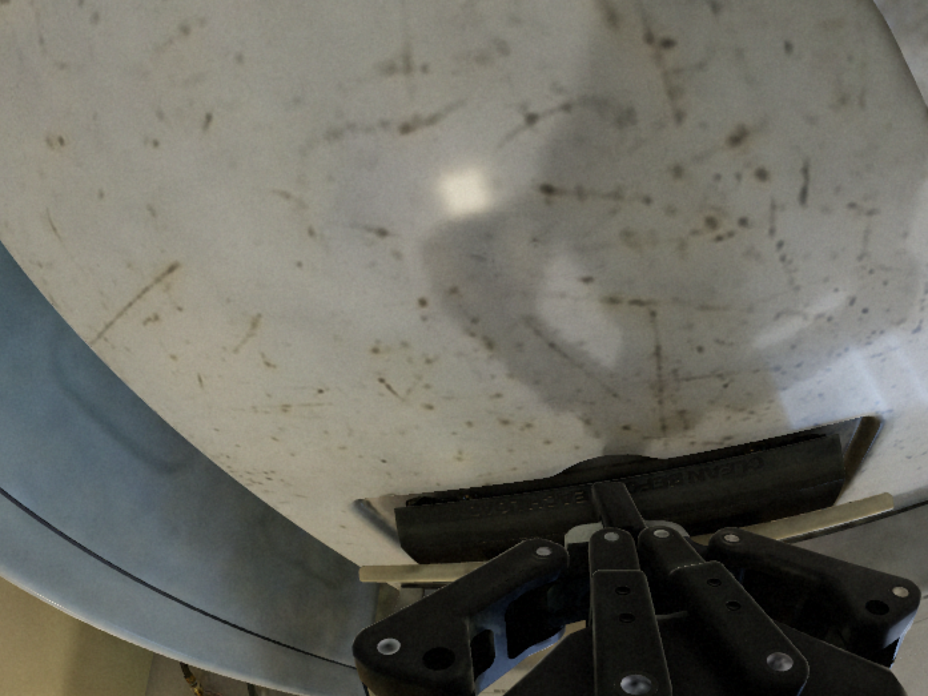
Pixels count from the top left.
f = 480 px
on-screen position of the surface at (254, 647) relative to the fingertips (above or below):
below
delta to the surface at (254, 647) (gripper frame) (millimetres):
left: 218, down: 159, forward: 71
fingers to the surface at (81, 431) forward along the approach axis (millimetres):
15
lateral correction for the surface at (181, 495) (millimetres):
left: 242
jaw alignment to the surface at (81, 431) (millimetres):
left: 263, up: 15
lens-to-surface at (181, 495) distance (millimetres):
237
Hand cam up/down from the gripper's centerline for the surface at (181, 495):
down
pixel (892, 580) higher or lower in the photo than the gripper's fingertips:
lower
